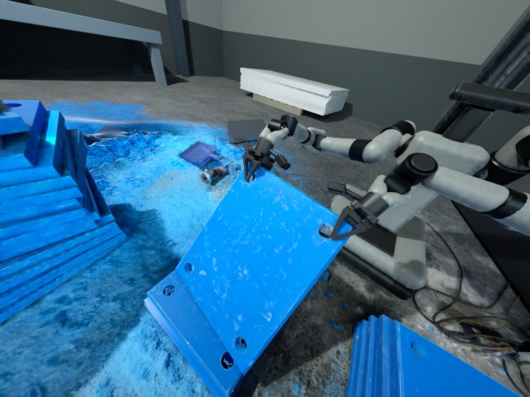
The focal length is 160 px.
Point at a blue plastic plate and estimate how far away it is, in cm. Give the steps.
Pixel: (246, 250)
Edge pixels: (207, 319), (303, 193)
Size in pixels = sqrt((303 - 207)^2 + (319 - 193)^2) = 158 px
Real size ≈ 48.6 cm
Depth = focal length * real size / size in pixels = 160 * 48.6 / 158 = 49.2 cm
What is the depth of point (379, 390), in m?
0.413
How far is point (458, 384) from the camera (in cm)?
40.4
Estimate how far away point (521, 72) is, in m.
0.451
